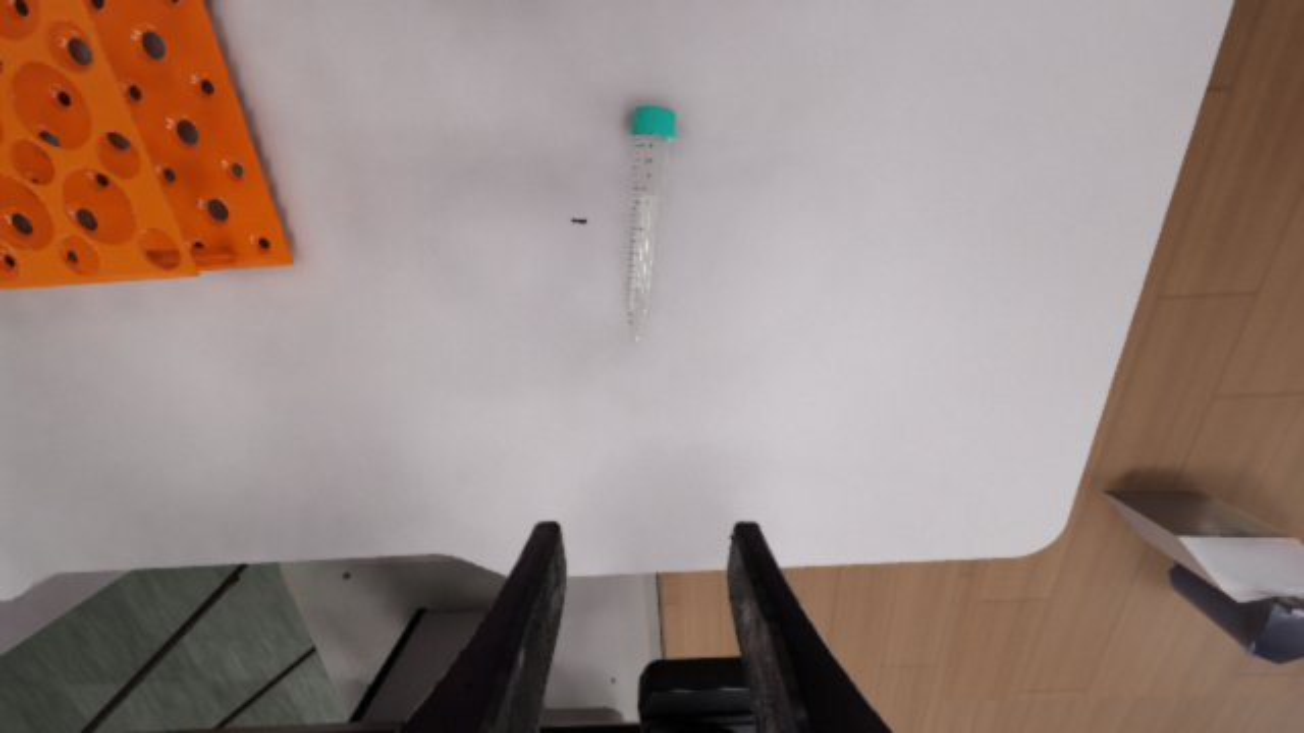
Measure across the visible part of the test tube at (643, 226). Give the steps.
True size ≈ 10.6 cm
Opposite edges: (632, 345), (653, 134)
Size in pixels = √((653 - 632)² + (345 - 134)²) = 212 px
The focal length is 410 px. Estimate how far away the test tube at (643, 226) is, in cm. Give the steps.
Depth = focal length · true size / size in pixels = 410 · 10.6 / 212 = 20.5 cm
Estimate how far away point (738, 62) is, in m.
0.198
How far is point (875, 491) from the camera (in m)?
0.279
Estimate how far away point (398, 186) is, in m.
0.219
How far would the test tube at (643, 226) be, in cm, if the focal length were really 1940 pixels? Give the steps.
Depth = focal length · true size / size in pixels = 1940 · 10.6 / 212 = 97.0 cm
